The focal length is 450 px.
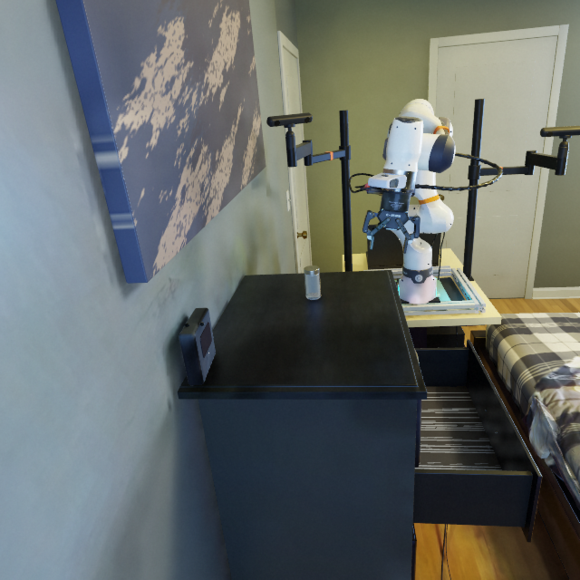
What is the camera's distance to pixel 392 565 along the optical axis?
3.506ft

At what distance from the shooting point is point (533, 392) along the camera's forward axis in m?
1.759

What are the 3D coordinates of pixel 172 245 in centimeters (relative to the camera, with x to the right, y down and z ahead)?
(-21.6, -8.3, 82.3)

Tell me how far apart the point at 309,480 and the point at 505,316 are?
1700mm

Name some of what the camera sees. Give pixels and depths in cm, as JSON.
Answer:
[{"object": "clear jar", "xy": [311, 293], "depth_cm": 126.3}]

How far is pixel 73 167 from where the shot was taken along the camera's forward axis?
23.56 inches

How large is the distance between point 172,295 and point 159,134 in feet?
1.028

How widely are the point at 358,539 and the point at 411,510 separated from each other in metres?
0.155

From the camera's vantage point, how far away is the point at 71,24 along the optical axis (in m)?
0.576

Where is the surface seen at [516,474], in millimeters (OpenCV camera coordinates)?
(492, 402, 973)

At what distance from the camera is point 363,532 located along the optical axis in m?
1.038

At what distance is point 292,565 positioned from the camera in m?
1.109

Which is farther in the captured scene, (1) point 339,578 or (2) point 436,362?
(2) point 436,362

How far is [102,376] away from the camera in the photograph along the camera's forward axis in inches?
25.72

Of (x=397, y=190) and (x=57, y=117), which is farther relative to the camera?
(x=397, y=190)

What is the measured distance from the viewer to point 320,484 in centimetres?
99.7

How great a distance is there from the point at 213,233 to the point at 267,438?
0.546 m

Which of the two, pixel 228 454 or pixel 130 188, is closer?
pixel 130 188
